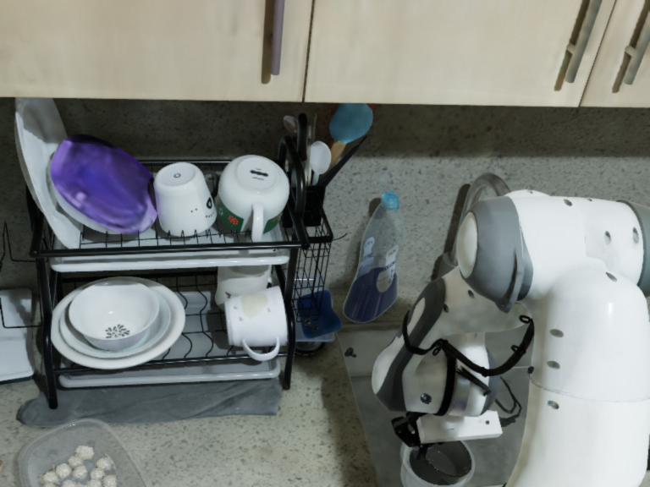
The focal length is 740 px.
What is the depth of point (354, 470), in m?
1.21
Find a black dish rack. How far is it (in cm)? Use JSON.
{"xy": [311, 200], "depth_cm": 133.6}
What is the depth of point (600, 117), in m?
1.44
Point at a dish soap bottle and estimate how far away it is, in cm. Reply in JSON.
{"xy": [366, 298], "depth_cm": 146.9}
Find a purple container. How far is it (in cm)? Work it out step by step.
Position in the image: (127, 199)
Opposite edges: (54, 153), (157, 215)
Size in pixels = sqrt((157 - 54)^2 + (215 - 153)^2) = 120 px
Actual size: about 18.0 cm
Distance from the camera = focal length * actual size / size in pixels = 740 * 18.0 / 120 = 111.0 cm
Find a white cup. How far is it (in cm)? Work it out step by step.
Position in the image: (173, 192)
Opposite edges: (155, 197), (213, 202)
Size in pixels = sqrt((213 - 155)^2 + (202 - 197)^2) = 58 px
Actual size: about 9.1 cm
Distance from the camera = focal length * actual size / size in pixels = 740 * 9.1 / 58 = 116.1 cm
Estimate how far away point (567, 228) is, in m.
0.71
